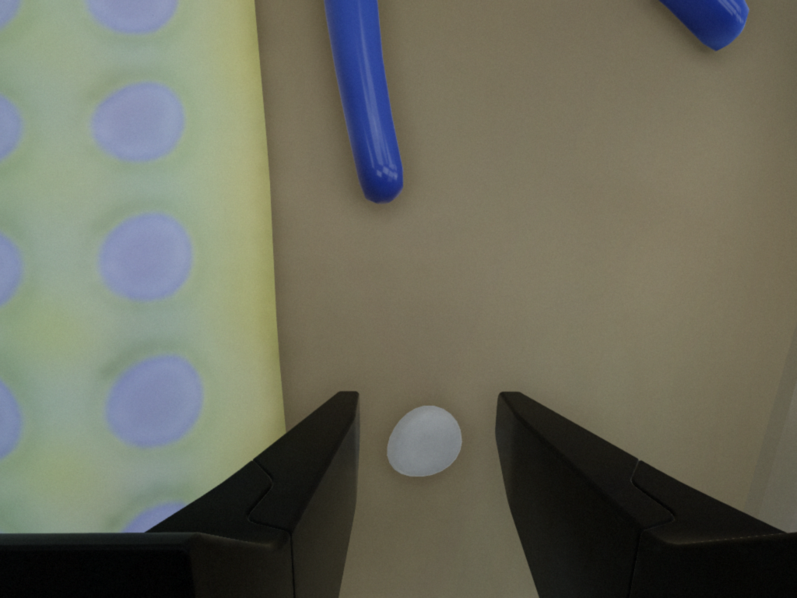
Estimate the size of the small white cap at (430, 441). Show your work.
Physical size ≈ 1.5 cm
Opposite edges: (388, 441), (461, 441)
Size in the image = 461 - 388 = 73 px
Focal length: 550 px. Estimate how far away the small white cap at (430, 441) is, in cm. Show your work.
Depth = focal length * physical size / size in the image = 550 * 1.5 / 73 = 11.3 cm
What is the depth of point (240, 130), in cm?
12.1
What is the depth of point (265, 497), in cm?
6.5
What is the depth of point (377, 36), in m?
0.12
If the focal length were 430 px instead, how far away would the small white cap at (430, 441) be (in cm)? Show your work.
Depth = focal length * physical size / size in the image = 430 * 1.5 / 73 = 8.8 cm
